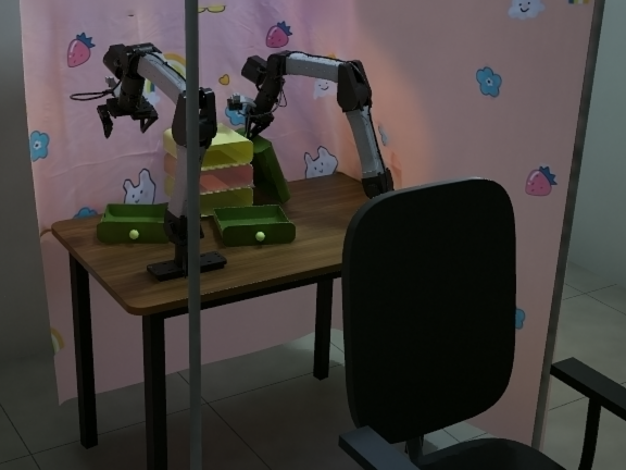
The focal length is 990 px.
Say the depth of the spot at pixel (497, 323). I need it in metres. Answer: Somewhere near 2.25 m.
How far off is the green drawer at (266, 181) from whoever took this picture? I need it in metres. Answer: The green drawer at (266, 181) sits about 3.12 m away.
depth of the spot at pixel (329, 187)
I need it in metres. Answer: I'd estimate 3.16 m.
Depth check: is the spot at pixel (237, 235) in front of the spot at pixel (573, 383) from the camera's point of view? Answer: no
Let me know the depth of the spot at pixel (77, 288). I need it in metres. Answer: Estimated at 2.85 m.
Estimate how far the green drawer at (266, 181) lies from the spot at pixel (7, 400) in the physical scene. I need it in metres. Answer: I get 1.15 m.
